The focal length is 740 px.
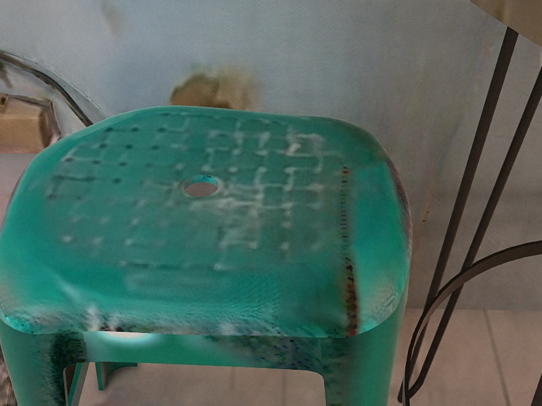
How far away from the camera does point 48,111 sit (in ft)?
2.895

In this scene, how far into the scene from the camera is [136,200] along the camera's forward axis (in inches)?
23.72

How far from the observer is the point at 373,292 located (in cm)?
53.7

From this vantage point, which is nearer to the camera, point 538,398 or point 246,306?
point 538,398

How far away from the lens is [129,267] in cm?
54.5

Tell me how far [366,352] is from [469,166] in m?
0.208

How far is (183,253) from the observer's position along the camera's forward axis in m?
0.555

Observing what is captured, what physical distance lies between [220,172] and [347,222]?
12.4 cm

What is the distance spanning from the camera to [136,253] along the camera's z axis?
55.6 cm

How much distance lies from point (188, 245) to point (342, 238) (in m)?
0.117

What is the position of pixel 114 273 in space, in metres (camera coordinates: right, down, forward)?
(-0.114, 0.051, 0.541)

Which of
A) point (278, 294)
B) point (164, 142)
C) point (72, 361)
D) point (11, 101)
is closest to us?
point (278, 294)

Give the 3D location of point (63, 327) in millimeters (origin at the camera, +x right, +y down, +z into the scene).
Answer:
(-151, 91, 543)

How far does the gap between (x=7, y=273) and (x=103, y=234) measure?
7.5 cm

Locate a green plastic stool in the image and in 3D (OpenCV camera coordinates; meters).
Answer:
(72,292), at (-0.143, 0.065, 0.536)

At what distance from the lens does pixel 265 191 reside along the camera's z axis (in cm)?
60.8

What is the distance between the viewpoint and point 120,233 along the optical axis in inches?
22.53

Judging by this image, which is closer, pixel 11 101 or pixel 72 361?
pixel 72 361
